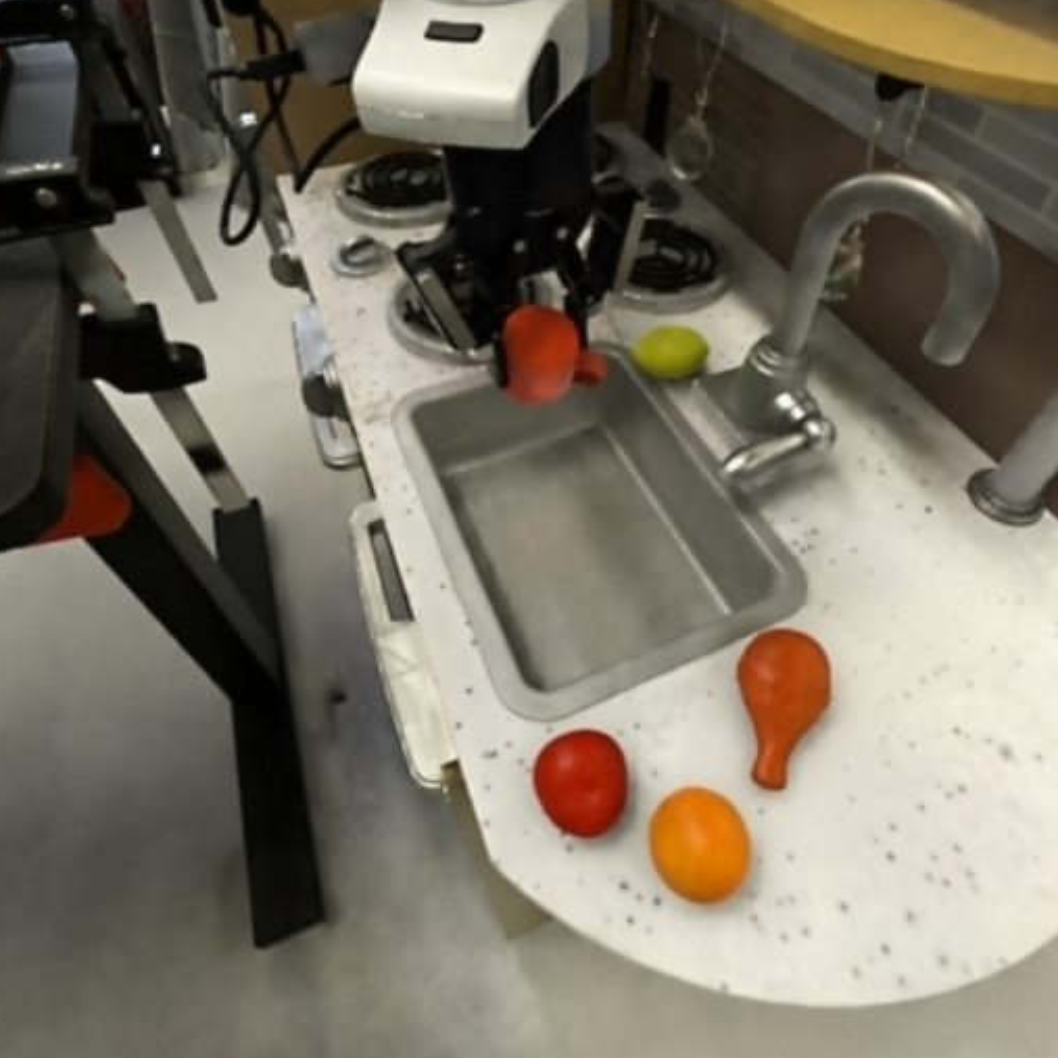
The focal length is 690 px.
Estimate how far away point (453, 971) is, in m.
0.72
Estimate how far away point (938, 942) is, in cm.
28.0
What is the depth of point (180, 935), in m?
0.74
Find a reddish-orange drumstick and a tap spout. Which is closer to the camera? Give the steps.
Reddish-orange drumstick: at (775, 702), depth ≈ 32.2 cm
Tap spout: at (794, 320), depth ≈ 39.0 cm
Comparison: 32.2 < 39.0
Closer to the camera: reddish-orange drumstick
